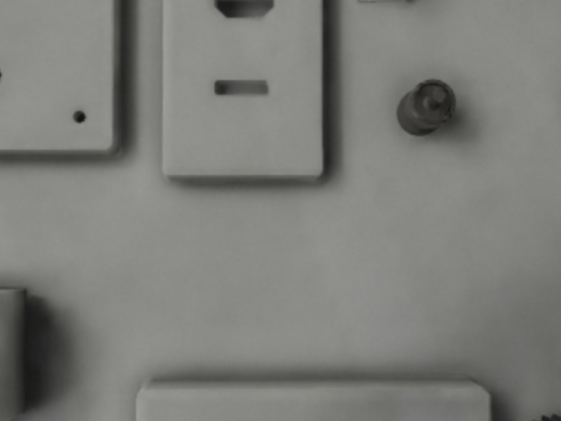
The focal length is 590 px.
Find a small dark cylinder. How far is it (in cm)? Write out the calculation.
Pixel: (416, 110)
Edges: (402, 127), (449, 86)
Size in the image = √((449 - 402)² + (127 - 86)²) = 62 px
Real size ≈ 1.9 cm
Distance from the camera = focal length · real size / size in the image = 590 · 1.9 / 62 = 18.1 cm
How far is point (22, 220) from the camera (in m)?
0.190
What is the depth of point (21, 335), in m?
0.186
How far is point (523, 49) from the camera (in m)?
0.192
